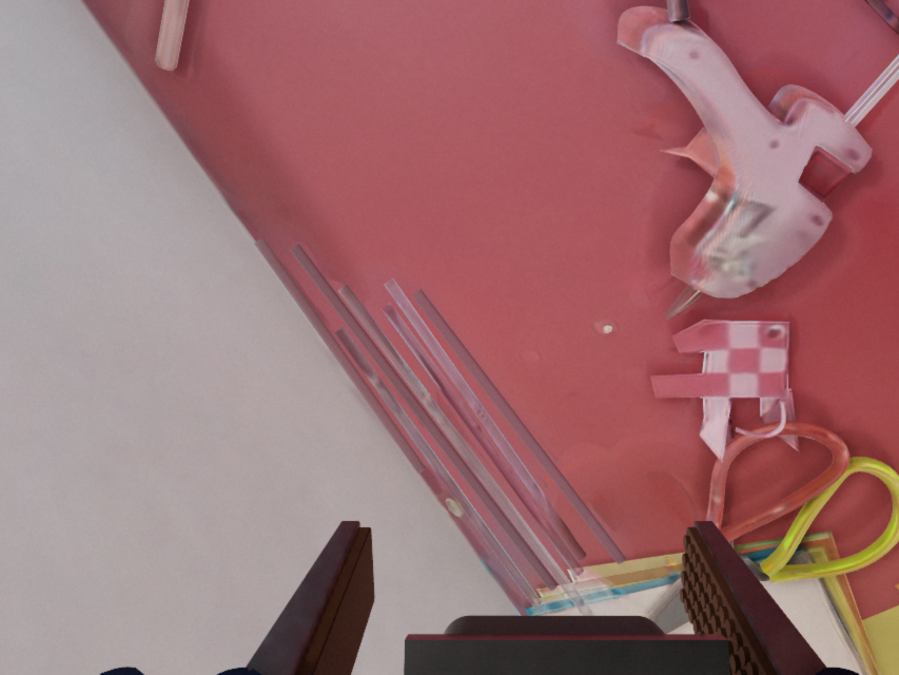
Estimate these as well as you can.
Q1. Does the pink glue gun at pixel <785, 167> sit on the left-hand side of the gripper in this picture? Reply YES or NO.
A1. NO

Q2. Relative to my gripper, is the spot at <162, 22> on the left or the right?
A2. From what I can see, left.

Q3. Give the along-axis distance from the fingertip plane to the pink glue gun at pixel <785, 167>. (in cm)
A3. 16.9 cm from the fingertips.

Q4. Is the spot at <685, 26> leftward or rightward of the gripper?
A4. I'd say right.

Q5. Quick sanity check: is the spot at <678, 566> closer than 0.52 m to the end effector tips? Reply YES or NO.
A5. YES

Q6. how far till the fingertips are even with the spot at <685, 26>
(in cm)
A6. About 17.7 cm along the axis.

